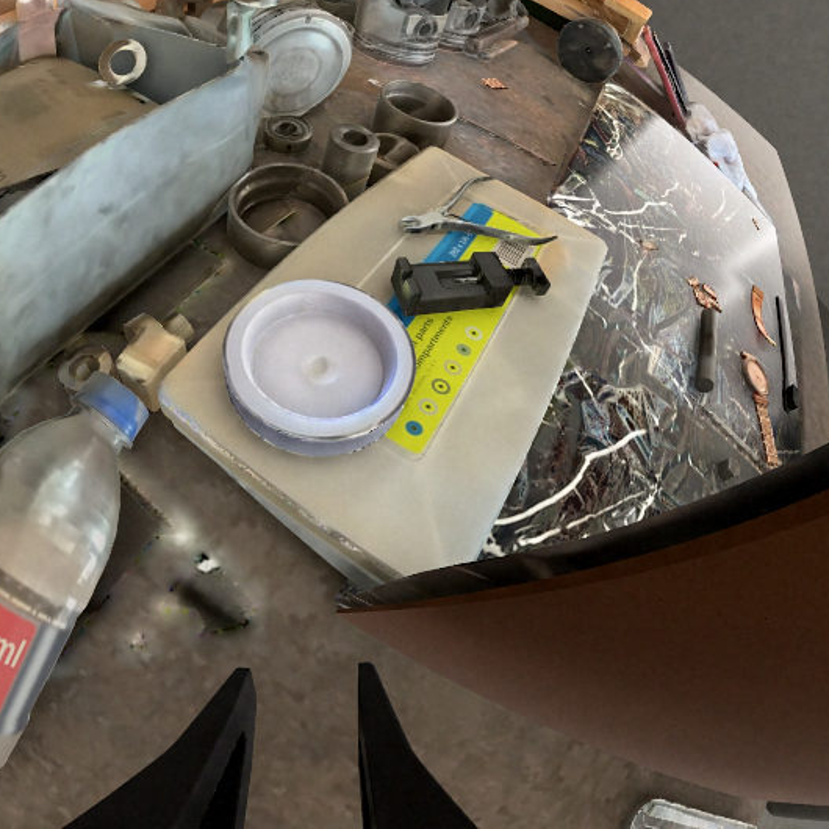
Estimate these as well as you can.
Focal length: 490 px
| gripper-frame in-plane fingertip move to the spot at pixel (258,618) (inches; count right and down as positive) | [-1.2, 2.6] |
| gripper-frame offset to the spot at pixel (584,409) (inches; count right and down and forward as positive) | [6.3, 0.5, 7.9] |
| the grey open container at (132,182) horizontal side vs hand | left |
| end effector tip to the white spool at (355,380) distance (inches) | 4.9 |
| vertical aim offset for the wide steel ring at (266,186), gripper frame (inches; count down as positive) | -4.8 |
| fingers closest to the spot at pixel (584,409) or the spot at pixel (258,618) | spot at pixel (258,618) |
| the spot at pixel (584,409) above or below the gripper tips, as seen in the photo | above |
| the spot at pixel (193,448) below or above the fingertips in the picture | above |
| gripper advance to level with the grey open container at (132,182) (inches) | 5.8 |
